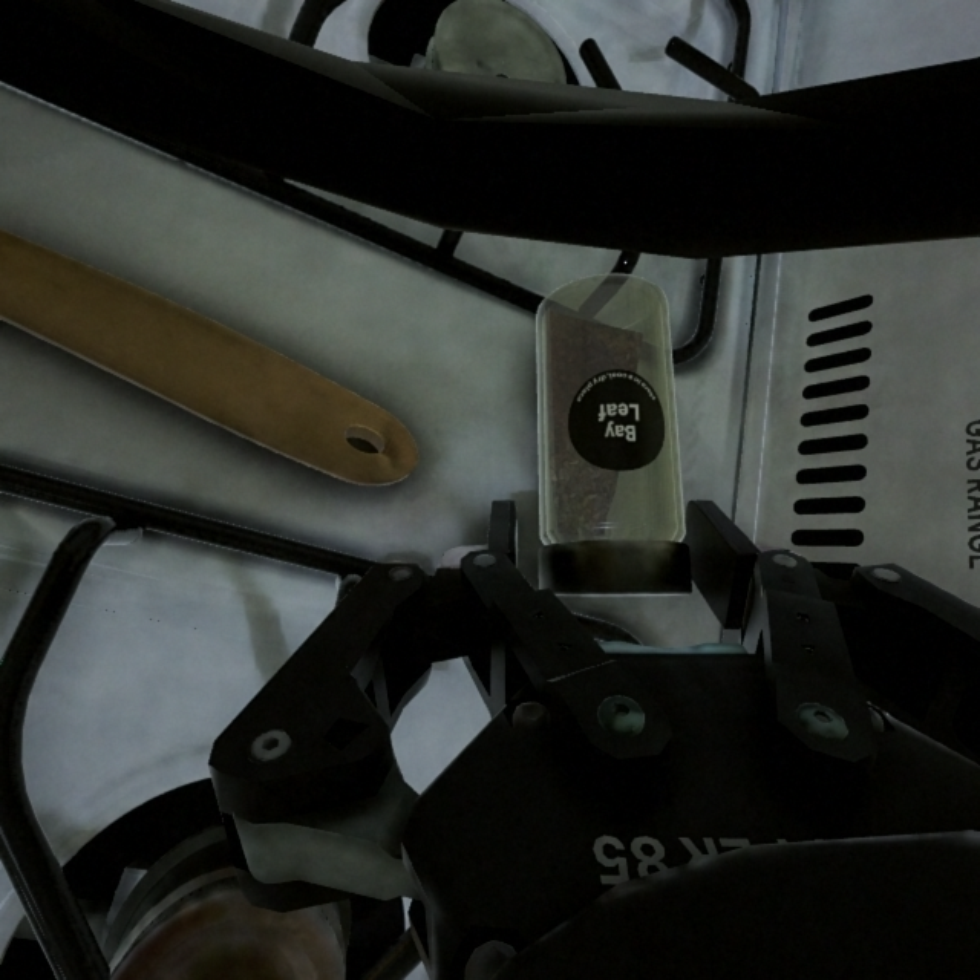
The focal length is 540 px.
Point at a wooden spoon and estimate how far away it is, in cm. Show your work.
Location: (109, 314)
Edge pixels: (179, 406), (220, 323)
Size in pixels = sqrt((220 - 179)**2 + (406 - 323)**2) = 93 px
Real size ~ 2.5 cm
Distance from the camera = focal length * real size / size in pixels = 540 * 2.5 / 93 = 14.5 cm
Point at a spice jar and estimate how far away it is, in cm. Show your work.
Location: (608, 473)
Edge pixels: (606, 274), (612, 538)
Size in pixels = sqrt((612 - 606)**2 + (538 - 274)**2) = 264 px
Real size ~ 7.7 cm
Distance from the camera = focal length * real size / size in pixels = 540 * 7.7 / 264 = 15.8 cm
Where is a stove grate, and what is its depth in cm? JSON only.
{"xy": [60, 574], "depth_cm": 10.8}
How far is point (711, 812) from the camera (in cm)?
6.7
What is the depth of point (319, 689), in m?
0.083
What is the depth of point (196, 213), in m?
0.160
